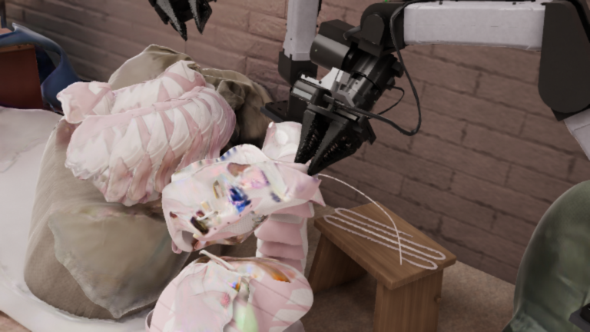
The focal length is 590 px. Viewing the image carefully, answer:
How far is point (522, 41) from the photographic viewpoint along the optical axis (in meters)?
0.70

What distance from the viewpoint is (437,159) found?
148.7cm

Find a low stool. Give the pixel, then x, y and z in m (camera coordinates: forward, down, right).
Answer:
(399, 292), at (1.157, 0.248, 0.206)

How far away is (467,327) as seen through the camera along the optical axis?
130.4 centimetres

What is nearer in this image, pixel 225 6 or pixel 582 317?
pixel 582 317

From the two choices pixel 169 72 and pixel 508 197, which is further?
pixel 508 197

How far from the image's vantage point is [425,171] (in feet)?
4.97

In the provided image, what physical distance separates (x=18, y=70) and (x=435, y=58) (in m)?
1.35

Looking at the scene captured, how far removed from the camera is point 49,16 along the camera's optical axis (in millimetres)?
2216

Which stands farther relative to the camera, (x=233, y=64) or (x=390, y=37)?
(x=233, y=64)

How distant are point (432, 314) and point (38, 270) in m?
0.82

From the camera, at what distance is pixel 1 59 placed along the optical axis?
74.11 inches

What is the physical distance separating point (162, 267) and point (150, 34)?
39.74 inches

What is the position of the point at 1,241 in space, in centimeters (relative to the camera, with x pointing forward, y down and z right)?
(137.0, 17.6, -68.4)

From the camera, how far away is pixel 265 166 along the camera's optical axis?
0.80 metres

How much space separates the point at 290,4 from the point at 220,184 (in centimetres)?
50.1

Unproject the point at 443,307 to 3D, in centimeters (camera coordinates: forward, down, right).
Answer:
(136.0, 32.5, 34.3)

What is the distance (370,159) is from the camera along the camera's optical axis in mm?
1598
